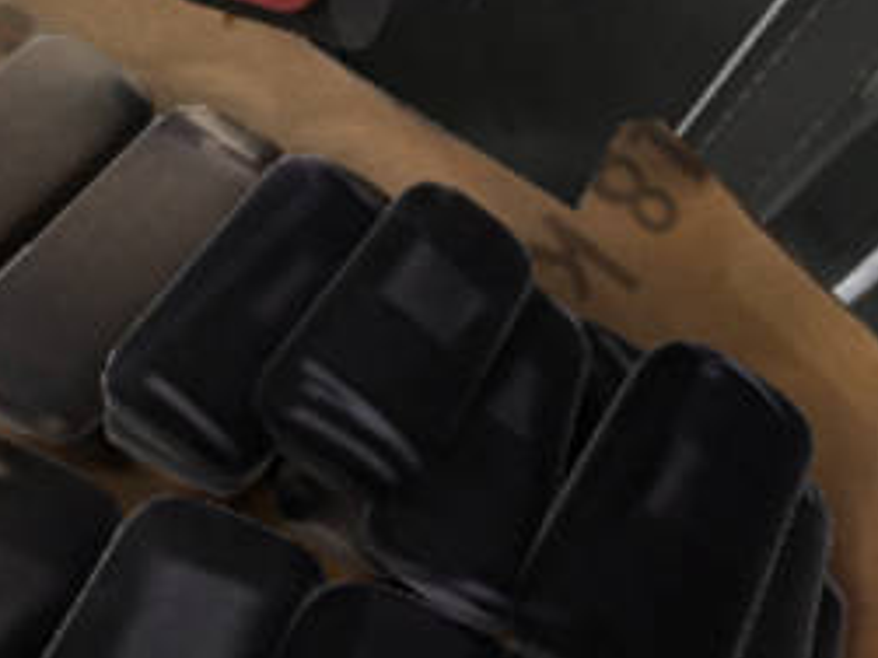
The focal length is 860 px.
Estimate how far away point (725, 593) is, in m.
0.17
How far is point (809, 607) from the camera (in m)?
0.20
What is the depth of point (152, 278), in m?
0.20
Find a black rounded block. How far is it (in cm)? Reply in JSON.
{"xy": [229, 306], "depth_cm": 18.0}
